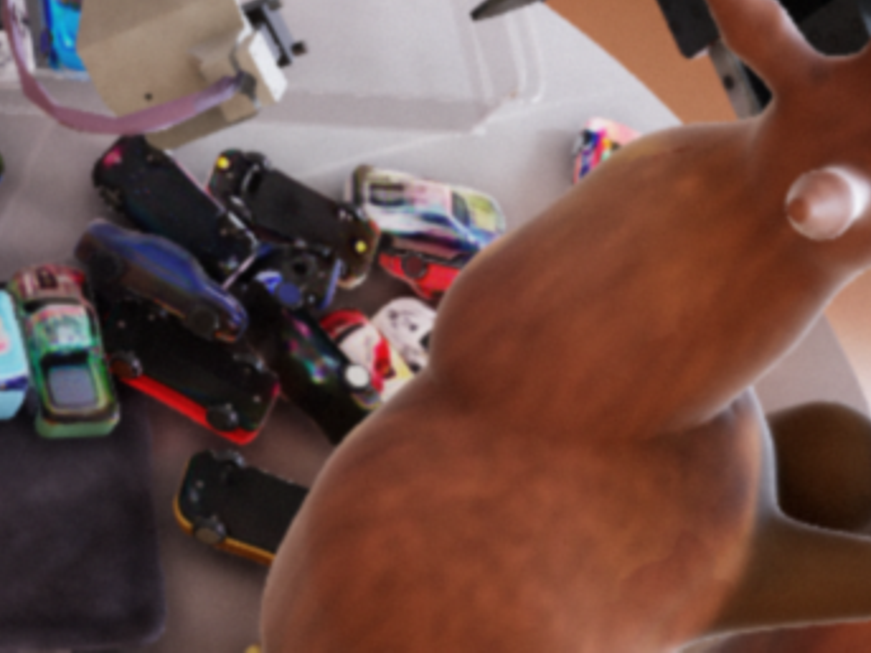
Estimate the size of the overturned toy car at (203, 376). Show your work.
True size ≈ 6.8 cm
Endpoints: (104, 321), (268, 412)
Size in pixels = √((268 - 104)² + (412 - 321)²) = 188 px
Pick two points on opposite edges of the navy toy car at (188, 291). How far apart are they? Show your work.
True size ≈ 6.8 cm
Endpoints: (83, 231), (246, 324)
Size in pixels = √((246 - 83)² + (324 - 231)²) = 188 px
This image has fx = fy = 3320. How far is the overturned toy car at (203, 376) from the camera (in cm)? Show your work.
Distance from the camera = focal length × true size / size in pixels = 3320 × 6.8 / 188 = 120.1 cm
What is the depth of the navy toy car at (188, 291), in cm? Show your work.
Distance from the camera = focal length × true size / size in pixels = 3320 × 6.8 / 188 = 120.1 cm
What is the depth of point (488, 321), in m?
0.855
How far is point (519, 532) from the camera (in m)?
0.845
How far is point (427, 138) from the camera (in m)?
1.329
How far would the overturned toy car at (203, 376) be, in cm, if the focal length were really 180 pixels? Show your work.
Distance from the camera = focal length × true size / size in pixels = 180 × 6.8 / 188 = 6.5 cm
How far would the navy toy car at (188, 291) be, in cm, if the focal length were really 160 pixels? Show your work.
Distance from the camera = focal length × true size / size in pixels = 160 × 6.8 / 188 = 5.8 cm
